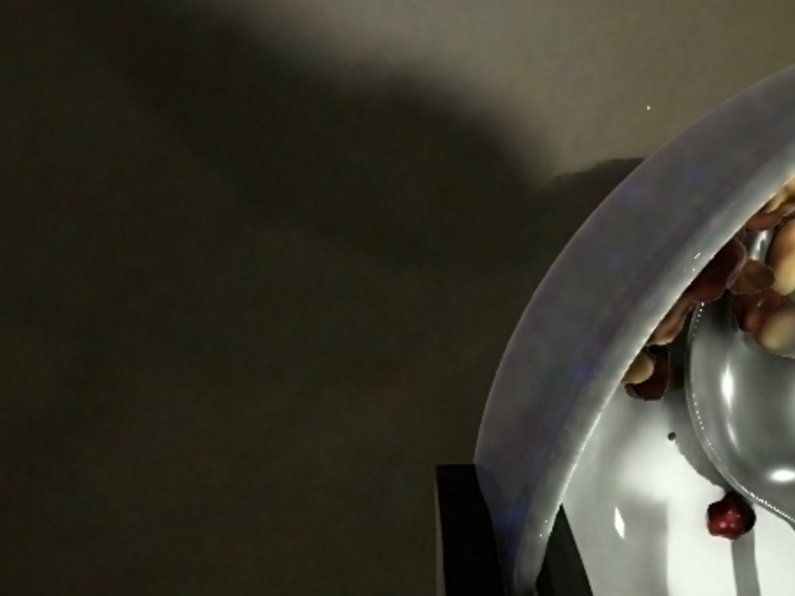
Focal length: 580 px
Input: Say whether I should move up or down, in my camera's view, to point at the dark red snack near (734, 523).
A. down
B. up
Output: A
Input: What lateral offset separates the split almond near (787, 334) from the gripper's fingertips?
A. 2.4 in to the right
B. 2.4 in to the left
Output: A
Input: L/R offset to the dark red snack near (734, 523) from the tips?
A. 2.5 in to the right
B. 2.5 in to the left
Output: A
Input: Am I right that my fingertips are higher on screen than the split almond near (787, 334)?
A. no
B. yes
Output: A
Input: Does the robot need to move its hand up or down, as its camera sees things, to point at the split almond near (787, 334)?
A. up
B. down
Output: A
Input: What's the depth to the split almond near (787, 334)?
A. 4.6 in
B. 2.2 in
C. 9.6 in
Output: A
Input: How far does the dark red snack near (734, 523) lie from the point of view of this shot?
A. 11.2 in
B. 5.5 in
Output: B
